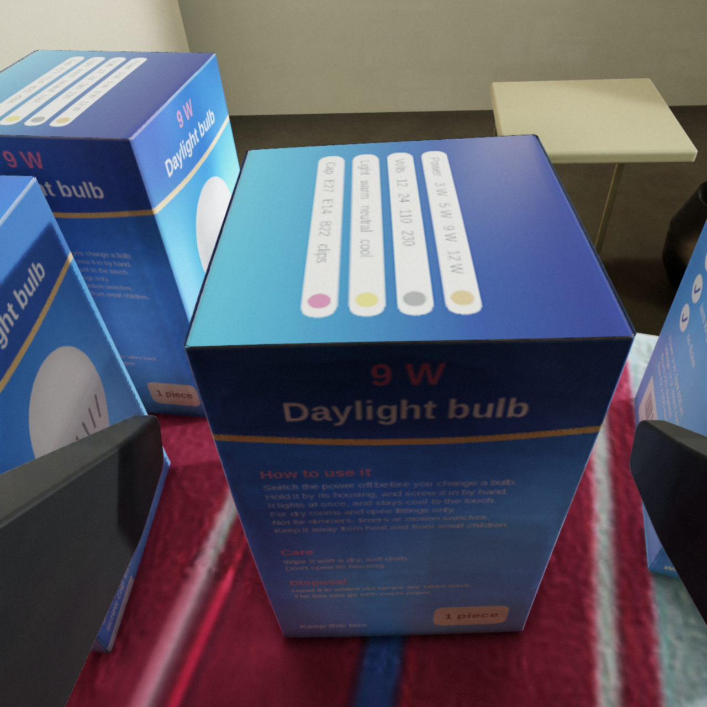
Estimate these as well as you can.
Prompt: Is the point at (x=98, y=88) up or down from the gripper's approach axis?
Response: up

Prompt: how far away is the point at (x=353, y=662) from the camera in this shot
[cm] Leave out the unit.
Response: 16.6

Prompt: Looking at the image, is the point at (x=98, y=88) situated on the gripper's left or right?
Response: left

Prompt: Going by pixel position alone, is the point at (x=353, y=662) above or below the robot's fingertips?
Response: below

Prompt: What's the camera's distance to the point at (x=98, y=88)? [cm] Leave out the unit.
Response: 18.1

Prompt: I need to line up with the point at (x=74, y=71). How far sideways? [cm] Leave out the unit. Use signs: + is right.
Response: -9.8

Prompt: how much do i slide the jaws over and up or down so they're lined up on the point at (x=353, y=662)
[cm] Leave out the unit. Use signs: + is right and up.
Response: [-0.8, -8.3]

